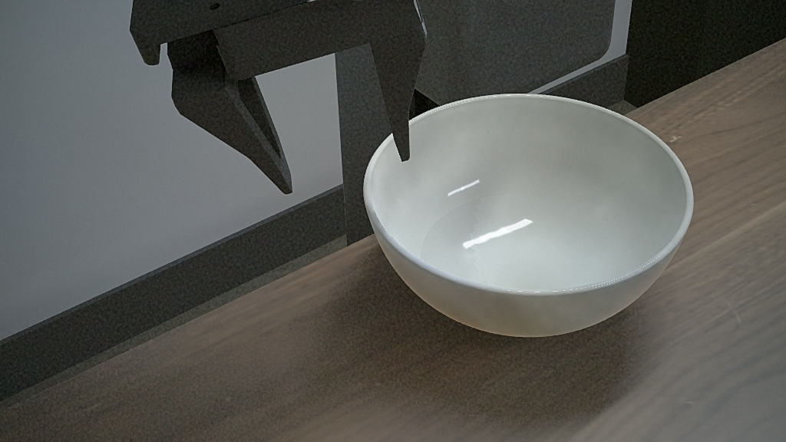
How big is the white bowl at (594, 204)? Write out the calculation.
Actual span ≈ 14.0 cm
Opposite edges: (368, 215), (692, 215)
Apparent span = 692 - 368 = 324 px
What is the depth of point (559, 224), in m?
0.552
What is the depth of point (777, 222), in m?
0.570
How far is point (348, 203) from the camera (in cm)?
115.2
